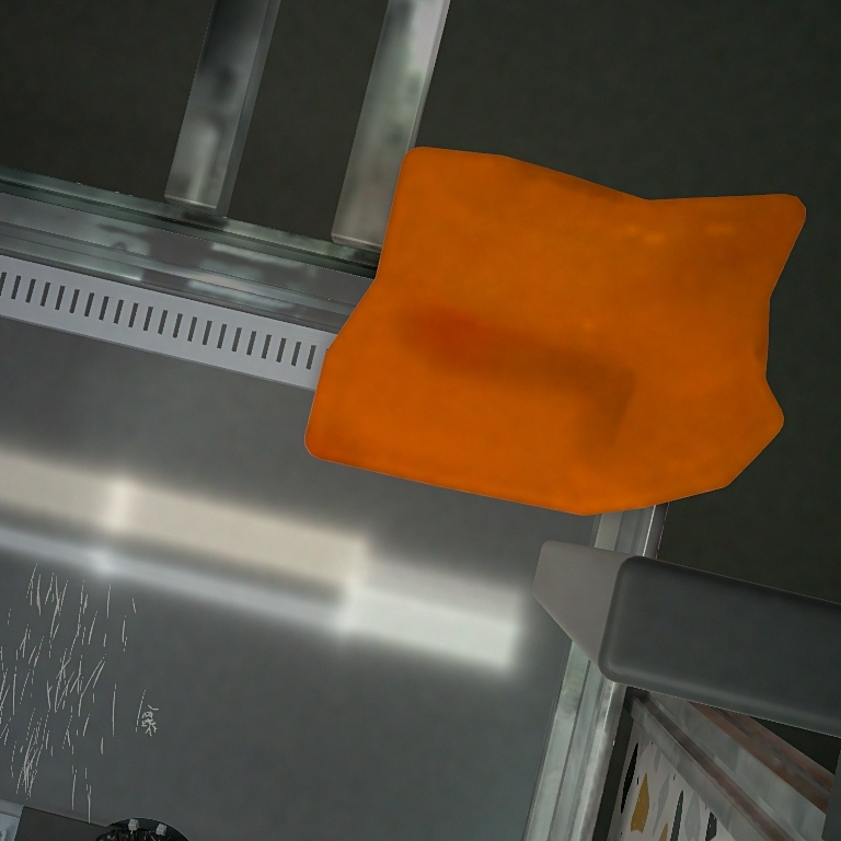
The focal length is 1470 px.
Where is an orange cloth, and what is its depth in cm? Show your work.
Position in the image: (669, 398)
Edges: (354, 309), (766, 366)
Size in the image = sqrt((766 - 354)^2 + (366 - 309)^2) = 416 px
True size: about 28.9 cm
Depth = focal length * true size / size in the image = 1470 * 28.9 / 416 = 102.1 cm
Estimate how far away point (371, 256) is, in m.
1.051
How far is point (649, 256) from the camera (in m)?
1.033
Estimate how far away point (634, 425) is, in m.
1.024
